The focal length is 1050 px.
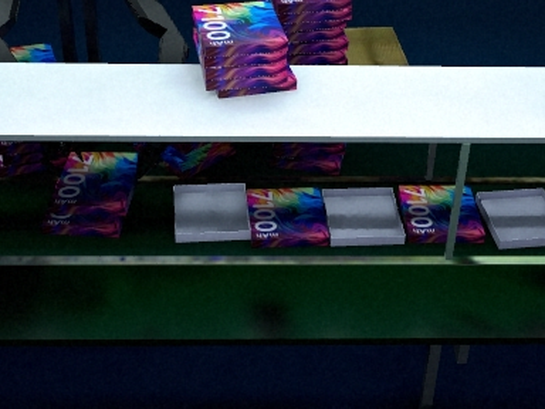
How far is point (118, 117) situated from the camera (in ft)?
10.600

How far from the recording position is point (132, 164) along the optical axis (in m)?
3.614

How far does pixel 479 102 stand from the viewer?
3348 millimetres

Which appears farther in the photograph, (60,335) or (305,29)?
(305,29)

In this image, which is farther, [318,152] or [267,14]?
[318,152]

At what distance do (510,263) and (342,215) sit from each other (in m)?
0.604

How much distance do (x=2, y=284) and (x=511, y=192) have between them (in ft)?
5.884

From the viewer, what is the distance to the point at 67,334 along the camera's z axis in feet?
10.346

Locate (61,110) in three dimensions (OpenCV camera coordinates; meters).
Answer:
(-0.652, -0.292, 3.257)

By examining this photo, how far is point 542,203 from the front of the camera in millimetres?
3752

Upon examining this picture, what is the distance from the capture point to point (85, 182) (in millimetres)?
3557

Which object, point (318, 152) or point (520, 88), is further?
point (318, 152)

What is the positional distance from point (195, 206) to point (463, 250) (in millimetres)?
944

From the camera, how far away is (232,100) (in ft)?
10.916

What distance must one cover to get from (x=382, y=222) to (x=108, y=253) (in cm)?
94.5

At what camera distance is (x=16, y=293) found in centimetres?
329.6

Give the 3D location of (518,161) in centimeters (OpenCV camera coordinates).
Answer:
(93.2, -16.4, 394.9)
